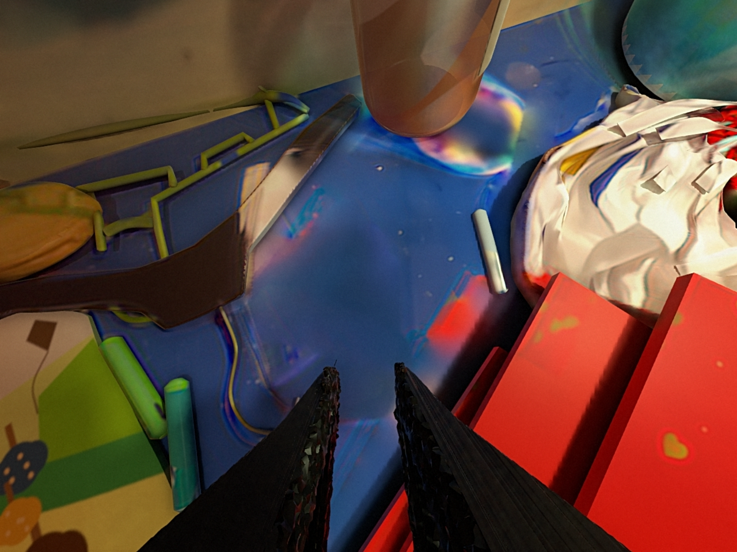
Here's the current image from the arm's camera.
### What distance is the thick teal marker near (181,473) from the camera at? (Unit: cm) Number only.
16.2

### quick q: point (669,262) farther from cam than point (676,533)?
Yep.

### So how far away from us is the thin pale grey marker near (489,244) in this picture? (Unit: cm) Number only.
19.1

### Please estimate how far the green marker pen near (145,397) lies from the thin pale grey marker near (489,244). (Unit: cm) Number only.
25.2

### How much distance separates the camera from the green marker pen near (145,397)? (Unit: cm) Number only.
17.9

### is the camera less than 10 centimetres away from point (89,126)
Nope.

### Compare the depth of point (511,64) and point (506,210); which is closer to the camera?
point (506,210)

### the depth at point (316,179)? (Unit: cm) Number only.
22.3

